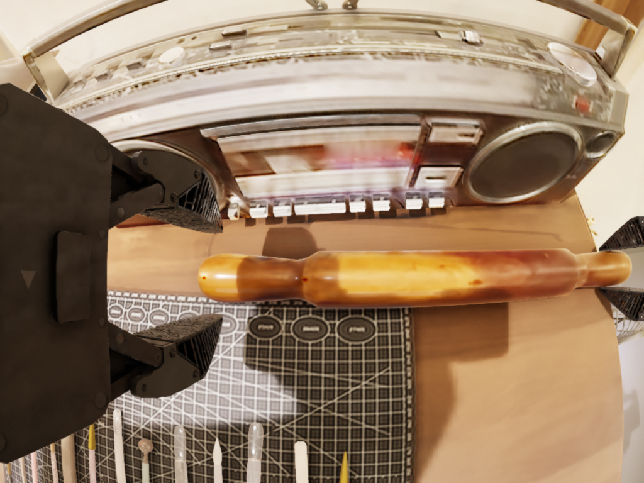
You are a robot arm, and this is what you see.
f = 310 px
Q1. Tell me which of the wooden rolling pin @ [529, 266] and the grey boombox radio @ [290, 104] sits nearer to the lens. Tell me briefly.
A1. Pretty sure it's the grey boombox radio.

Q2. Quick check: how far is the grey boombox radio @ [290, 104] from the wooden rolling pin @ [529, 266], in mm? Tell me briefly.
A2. Best guess: 203 millimetres.

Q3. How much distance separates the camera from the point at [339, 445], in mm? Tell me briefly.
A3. It's 195 millimetres away.

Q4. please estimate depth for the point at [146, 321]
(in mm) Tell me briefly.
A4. I'd say 237 millimetres.

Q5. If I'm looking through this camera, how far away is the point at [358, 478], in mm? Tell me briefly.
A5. The point at [358, 478] sits about 183 millimetres away.

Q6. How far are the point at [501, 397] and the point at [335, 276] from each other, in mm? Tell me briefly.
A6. The distance is about 169 millimetres.

